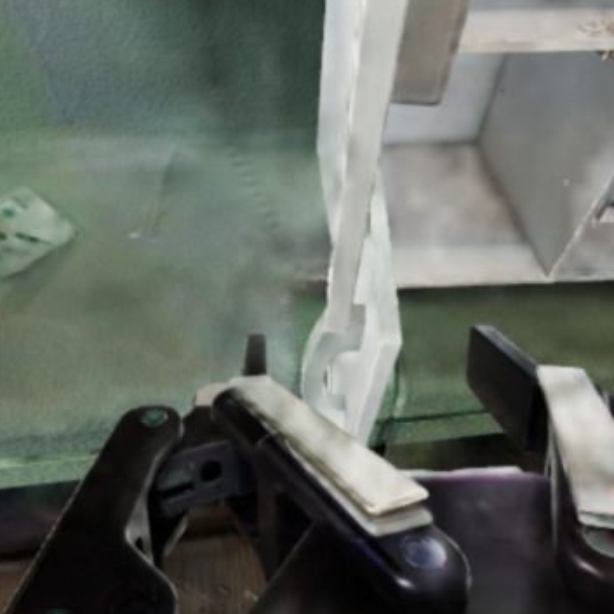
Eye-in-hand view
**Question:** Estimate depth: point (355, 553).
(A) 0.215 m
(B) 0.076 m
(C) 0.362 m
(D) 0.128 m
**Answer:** B

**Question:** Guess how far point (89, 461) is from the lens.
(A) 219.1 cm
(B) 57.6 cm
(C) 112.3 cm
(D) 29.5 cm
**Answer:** B

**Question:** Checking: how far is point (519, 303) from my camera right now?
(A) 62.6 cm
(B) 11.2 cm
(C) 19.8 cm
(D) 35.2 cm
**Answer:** A

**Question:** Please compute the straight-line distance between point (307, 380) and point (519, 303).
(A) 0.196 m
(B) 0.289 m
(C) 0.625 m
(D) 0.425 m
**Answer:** D

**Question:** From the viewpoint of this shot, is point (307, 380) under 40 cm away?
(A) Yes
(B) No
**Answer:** A

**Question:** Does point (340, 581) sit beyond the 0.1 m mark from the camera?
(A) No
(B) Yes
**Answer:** A

